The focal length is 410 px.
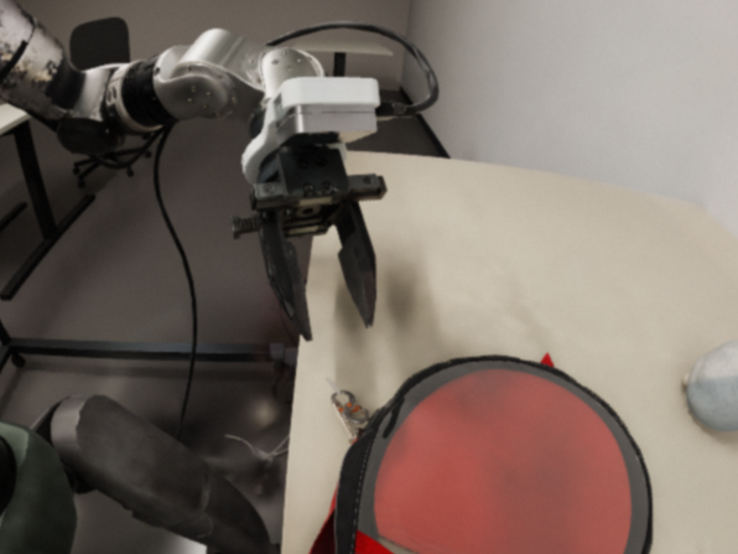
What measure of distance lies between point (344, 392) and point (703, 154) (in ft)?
3.052

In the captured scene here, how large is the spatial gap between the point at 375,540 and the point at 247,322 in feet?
4.349

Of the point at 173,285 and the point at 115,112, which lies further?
the point at 173,285

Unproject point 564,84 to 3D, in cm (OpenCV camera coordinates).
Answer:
(70.1, -70.3, 126.5)

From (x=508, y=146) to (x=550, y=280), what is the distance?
1.613 meters

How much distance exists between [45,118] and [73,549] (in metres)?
1.018

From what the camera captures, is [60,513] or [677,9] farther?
[677,9]

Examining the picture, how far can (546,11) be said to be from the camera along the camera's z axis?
1.316 m

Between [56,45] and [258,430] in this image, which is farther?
[258,430]

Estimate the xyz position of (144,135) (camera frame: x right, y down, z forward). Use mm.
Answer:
(-194, -125, 306)

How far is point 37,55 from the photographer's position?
0.200 metres

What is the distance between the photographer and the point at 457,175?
585 mm

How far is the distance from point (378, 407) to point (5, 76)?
35.6 cm

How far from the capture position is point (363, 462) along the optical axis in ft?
0.597

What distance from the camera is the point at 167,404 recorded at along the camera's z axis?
3.571 ft

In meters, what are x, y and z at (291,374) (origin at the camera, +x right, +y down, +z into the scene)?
(-0.241, 0.303, 1.237)

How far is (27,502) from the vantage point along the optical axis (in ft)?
0.646

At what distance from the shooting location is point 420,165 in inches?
23.72

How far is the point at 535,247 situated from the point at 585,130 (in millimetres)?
999

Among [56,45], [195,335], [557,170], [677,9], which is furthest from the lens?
[557,170]

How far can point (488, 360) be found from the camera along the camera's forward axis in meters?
0.262

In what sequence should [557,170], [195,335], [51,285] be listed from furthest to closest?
1. [51,285]
2. [557,170]
3. [195,335]

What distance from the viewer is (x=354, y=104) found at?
18.1 cm
